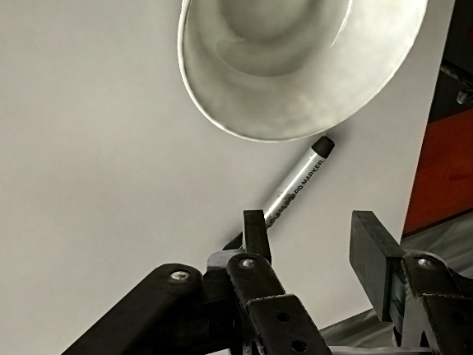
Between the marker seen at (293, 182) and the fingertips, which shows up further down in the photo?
The fingertips
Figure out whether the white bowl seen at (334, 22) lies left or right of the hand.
Right
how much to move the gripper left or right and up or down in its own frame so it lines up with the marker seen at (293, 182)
21 millimetres right, 40 millimetres down
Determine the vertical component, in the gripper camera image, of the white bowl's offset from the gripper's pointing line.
79 millimetres up
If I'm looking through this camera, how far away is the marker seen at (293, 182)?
342 millimetres
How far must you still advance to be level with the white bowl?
110 millimetres
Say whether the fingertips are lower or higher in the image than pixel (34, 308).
Higher
